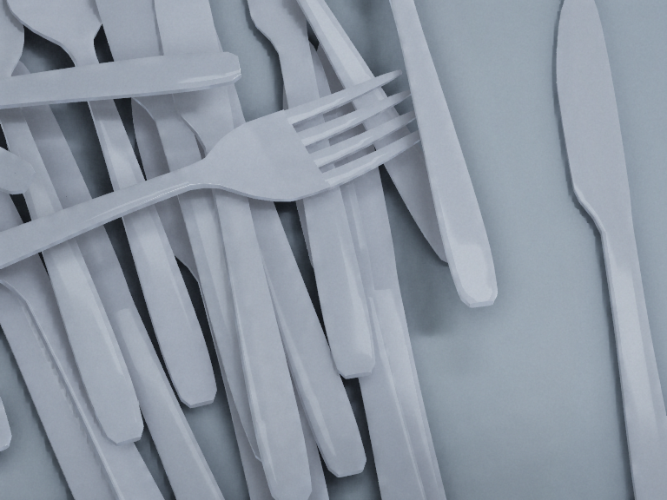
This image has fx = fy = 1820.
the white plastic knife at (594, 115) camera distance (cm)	44
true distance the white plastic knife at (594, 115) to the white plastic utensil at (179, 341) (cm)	12
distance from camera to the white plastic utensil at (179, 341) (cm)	39
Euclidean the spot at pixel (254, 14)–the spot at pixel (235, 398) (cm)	11
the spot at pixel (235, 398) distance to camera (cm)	39
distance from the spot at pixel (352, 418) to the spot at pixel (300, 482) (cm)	2
